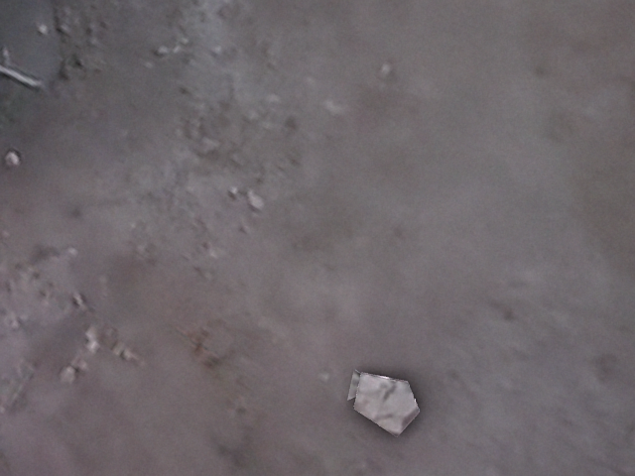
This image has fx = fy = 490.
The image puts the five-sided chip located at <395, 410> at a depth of thirteen inches.
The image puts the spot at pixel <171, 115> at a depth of fifteen inches.
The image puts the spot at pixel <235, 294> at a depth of fourteen inches.
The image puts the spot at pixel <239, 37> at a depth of fifteen inches.
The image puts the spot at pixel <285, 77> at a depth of fifteen inches.
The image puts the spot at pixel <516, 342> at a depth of thirteen inches.
